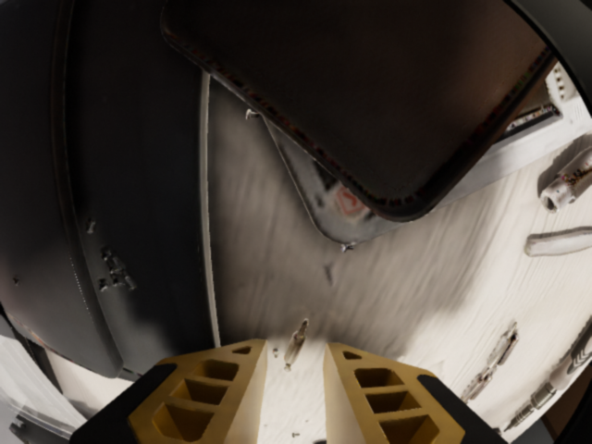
### For the point at (254, 69) and the point at (15, 303), whose distance to the camera is larger? Answer in a sentence.
The point at (15, 303) sits farther back.

### I'd like to know the distance between the grey pry stick near (548, 247) and the point at (112, 277). Tell me briefly.
Around 148 mm.

### Check whether the distance from the camera to the grey pry stick near (548, 247) exceeds 130 mm.
nope

### does the point at (505, 143) sit further than 32 mm away from the lens
yep

### What's the z-distance of the point at (112, 277) from the camera? Tell me briefly.
71 mm.

### For the log: distance between the point at (46, 318) and the point at (505, 143)? Tell me briefly.
roughly 164 mm

